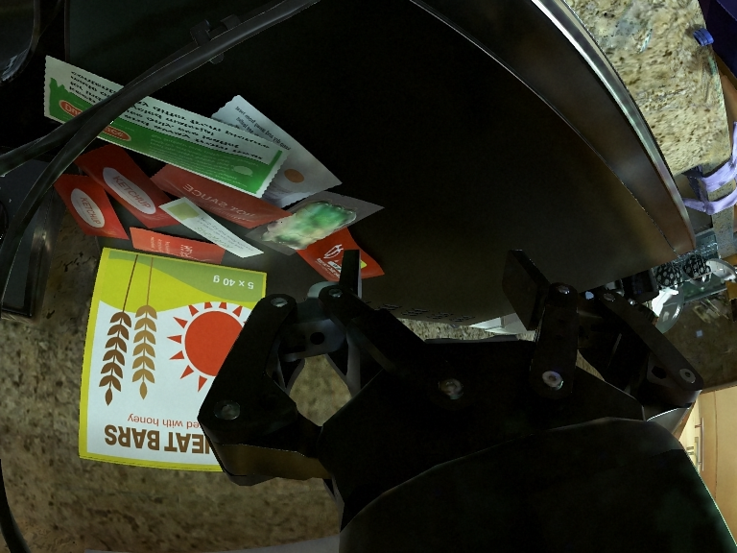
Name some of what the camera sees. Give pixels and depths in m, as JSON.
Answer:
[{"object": "white sachet", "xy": [183, 207], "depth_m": 0.165}, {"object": "ketchup sachet", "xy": [95, 208], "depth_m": 0.163}, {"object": "hot sauce sachet", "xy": [204, 194], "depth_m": 0.157}, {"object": "red sachet", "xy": [180, 250], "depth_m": 0.222}]

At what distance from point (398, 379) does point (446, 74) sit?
9.9cm

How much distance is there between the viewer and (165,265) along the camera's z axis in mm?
243

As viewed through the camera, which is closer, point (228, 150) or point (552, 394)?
point (552, 394)

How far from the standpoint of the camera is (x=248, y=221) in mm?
196

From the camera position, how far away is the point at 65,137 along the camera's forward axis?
0.06 m

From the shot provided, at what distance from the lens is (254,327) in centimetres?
10.2

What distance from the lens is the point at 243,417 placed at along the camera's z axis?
74 millimetres

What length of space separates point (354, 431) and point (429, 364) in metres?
0.02

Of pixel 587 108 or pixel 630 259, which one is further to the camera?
pixel 630 259

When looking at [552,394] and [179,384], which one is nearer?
[552,394]

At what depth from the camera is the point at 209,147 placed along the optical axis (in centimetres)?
12.4

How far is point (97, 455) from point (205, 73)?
9.51 inches

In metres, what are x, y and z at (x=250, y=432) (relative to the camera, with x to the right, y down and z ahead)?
(-0.026, 0.035, 0.072)

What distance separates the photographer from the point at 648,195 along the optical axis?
0.18 metres

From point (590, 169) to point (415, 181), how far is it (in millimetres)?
93

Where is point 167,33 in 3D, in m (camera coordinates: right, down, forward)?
(-0.063, -0.076, 0.083)

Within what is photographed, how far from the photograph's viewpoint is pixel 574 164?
15.3cm
